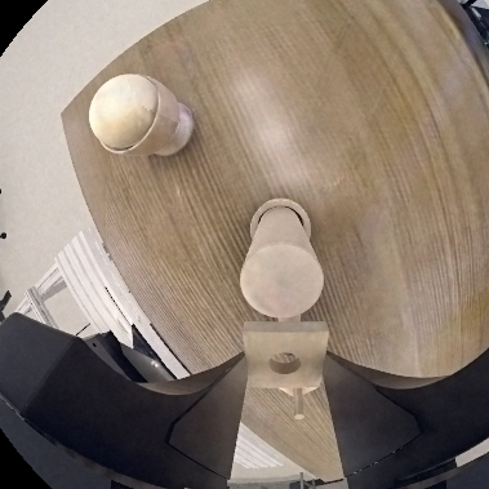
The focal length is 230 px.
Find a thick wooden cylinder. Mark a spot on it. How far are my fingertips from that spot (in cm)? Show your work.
Where the fingertips would meet: pixel (283, 357), depth: about 11.8 cm
Thick wooden cylinder: pixel (280, 267), depth: about 7.5 cm
Ahead = object depth - fingertip depth = 7.5 - 11.8 = -4.3 cm
Right of the fingertips: about -0.2 cm
Down from the fingertips: about -5.6 cm
Distance = sqrt(ahead^2 + right^2 + down^2) = sqrt((-4.3)^2 + (-0.2)^2 + (-5.6)^2) = 7.1 cm
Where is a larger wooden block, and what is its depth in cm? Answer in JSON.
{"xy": [266, 370], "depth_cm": 11.3}
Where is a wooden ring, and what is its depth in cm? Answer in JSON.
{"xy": [283, 203], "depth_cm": 14.4}
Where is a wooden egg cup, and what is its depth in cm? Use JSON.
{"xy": [170, 125], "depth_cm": 10.8}
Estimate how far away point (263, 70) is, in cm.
13.3
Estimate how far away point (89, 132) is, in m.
0.142
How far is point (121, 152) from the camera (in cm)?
9.7
